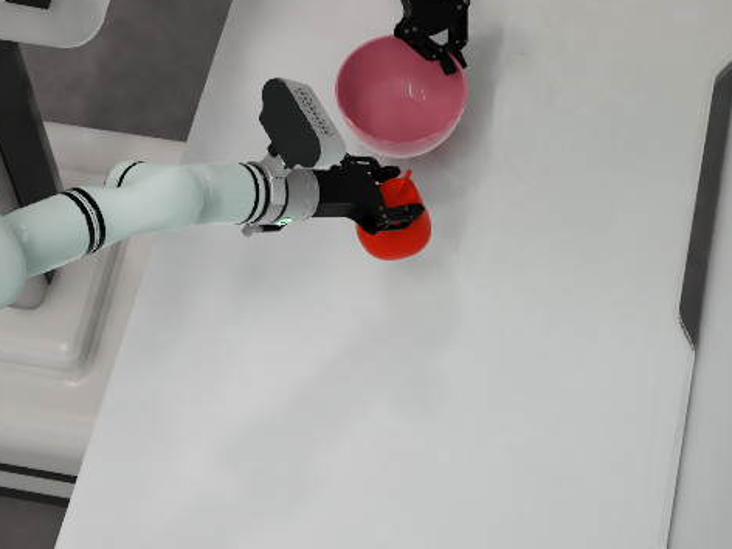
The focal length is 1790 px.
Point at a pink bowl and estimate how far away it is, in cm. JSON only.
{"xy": [386, 115], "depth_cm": 202.9}
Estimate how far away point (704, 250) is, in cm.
210.7
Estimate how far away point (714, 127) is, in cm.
238.1
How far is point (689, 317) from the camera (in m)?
2.16
